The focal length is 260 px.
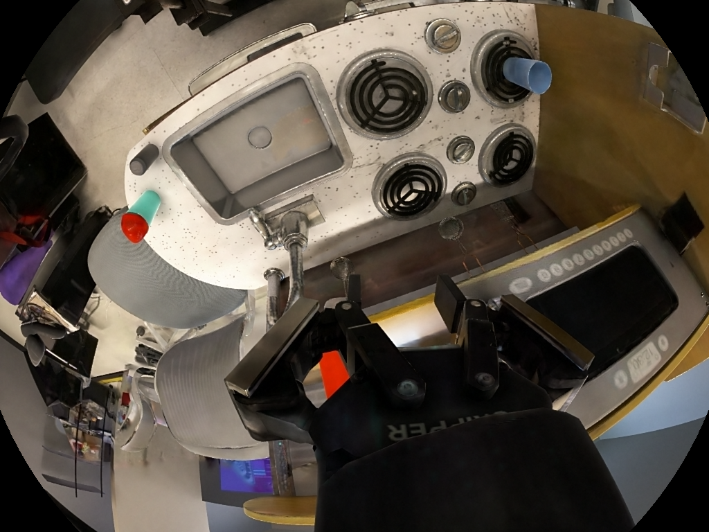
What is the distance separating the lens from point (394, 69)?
0.261m

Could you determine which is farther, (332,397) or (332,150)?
(332,150)

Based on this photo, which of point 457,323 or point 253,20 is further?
point 253,20

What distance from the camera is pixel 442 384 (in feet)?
0.250

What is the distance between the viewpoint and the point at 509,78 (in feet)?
0.857

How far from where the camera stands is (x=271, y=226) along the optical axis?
0.415 m

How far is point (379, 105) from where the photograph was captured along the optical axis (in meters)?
0.301

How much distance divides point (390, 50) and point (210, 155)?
0.326 metres

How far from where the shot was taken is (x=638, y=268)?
0.169m

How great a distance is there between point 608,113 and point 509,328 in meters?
0.357

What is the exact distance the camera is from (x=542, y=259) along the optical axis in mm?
216

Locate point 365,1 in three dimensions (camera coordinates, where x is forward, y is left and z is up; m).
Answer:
(0.511, -0.032, 0.800)

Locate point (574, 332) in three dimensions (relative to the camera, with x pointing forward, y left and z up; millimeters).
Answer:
(173, -197, -59)

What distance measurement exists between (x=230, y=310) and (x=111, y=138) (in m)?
0.835

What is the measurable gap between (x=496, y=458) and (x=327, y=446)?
0.147 ft

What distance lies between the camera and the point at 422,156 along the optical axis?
0.374m

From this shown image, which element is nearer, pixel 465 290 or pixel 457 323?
pixel 457 323

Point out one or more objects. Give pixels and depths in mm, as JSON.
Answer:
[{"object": "blue cup", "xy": [535, 75], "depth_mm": 237}, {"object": "red toy food", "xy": [133, 223], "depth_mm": 274}, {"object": "sink basin", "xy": [244, 141], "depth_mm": 373}, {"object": "stove knob", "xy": [441, 33], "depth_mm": 229}, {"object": "faucet", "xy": [298, 282], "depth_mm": 326}]
